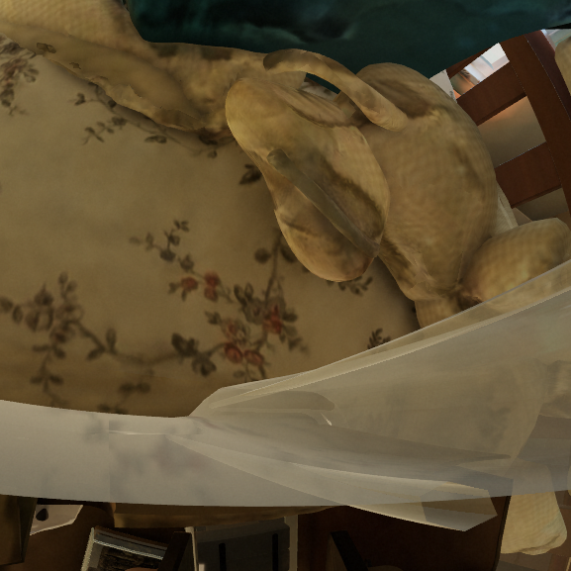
**Question:** Figure out whether the spot at pixel (100, 284) lies left or right of the hand. Tell me briefly.
**Answer:** Left, that's it.

**Question:** Figure out whether the spot at pixel (125, 306) lies left or right of the hand. Tell me briefly.
**Answer:** Left, that's it.

**Question:** Figure out whether the spot at pixel (79, 201) lies left or right of the hand. Tell me briefly.
**Answer:** Left, that's it.

**Question:** How far should I advance the hand so its fingertips are level with the spot at pixel (125, 306)? Tell me briefly.
**Answer:** 10mm.

**Question:** So how far away from us is the spot at pixel (100, 284) in this picture? Answer in a sentence.
**Answer:** The spot at pixel (100, 284) sits about 139mm away.

**Question:** Forward distance along the gripper's pointing direction, fingertips to the spot at pixel (79, 201)? Tell me briefly.
**Answer:** 7mm forward.

